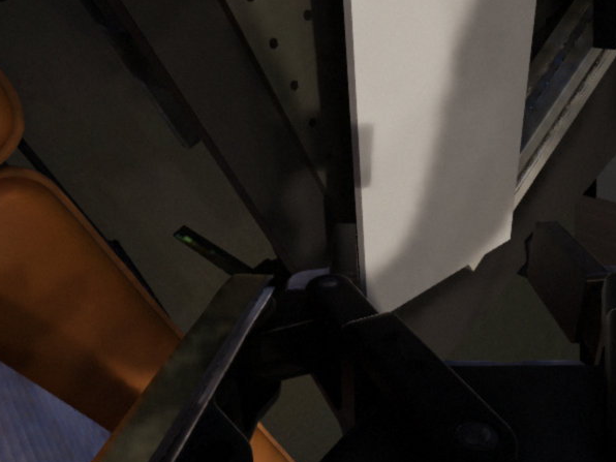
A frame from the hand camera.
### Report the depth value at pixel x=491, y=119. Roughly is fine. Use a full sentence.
The distance from the camera to pixel x=491, y=119 is 33 centimeters.

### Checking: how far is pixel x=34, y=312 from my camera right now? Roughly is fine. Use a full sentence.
The picture puts pixel x=34, y=312 at a depth of 29 centimeters.

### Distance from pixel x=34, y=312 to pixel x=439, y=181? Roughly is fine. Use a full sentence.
Taking depth into account, pixel x=439, y=181 and pixel x=34, y=312 are 25 centimeters apart.

